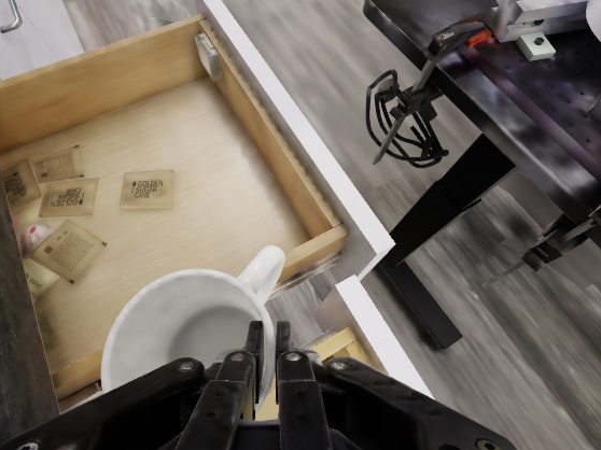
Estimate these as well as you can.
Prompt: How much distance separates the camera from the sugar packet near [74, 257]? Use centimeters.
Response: The sugar packet near [74, 257] sits about 34.8 centimeters away.

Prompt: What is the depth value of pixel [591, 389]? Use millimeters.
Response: Pixel [591, 389] sits about 1021 millimeters away.

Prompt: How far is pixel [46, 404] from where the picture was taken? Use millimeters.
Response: Pixel [46, 404] sits about 190 millimeters away.

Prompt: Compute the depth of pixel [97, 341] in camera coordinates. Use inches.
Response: 12.6 inches.

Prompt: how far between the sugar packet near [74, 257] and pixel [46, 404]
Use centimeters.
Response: Close to 19.9 centimeters.

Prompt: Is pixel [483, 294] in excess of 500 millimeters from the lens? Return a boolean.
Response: True

